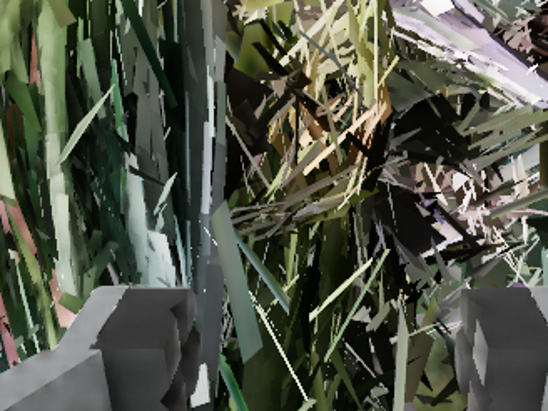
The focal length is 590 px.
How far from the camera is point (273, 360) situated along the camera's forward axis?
32.4cm

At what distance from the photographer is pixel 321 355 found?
1.088ft

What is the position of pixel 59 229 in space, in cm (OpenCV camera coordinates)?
(-9.3, 1.0, 27.2)

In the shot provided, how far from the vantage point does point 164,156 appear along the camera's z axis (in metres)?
0.286

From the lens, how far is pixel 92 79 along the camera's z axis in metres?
0.269

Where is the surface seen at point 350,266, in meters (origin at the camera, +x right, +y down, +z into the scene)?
(0.044, 0.034, 0.338)

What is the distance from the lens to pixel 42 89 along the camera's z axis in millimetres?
252

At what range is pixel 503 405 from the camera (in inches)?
3.14

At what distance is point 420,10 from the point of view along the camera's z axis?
1.080ft

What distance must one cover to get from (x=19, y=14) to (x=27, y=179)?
6.9 centimetres

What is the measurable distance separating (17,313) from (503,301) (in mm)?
245

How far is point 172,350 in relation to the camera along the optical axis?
0.085 meters

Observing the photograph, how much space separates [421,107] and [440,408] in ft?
0.697

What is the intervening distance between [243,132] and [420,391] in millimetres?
243

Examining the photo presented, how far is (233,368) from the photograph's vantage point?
13.11 inches

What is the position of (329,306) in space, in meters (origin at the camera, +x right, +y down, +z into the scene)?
(0.032, 0.056, 0.332)
